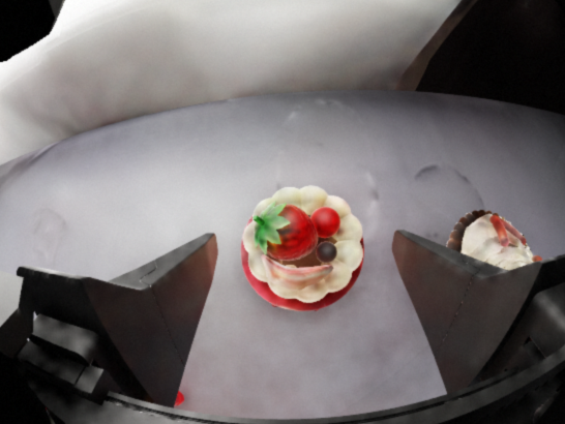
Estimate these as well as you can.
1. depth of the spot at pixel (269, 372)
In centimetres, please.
Approx. 13.6 centimetres
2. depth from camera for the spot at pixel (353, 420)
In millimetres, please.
Approx. 37 millimetres
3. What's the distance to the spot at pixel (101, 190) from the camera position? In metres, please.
Approx. 0.183 metres
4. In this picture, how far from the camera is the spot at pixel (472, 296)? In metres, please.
Approx. 0.059 metres
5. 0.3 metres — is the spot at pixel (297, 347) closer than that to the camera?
Yes
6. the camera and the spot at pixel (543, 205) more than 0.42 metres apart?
No
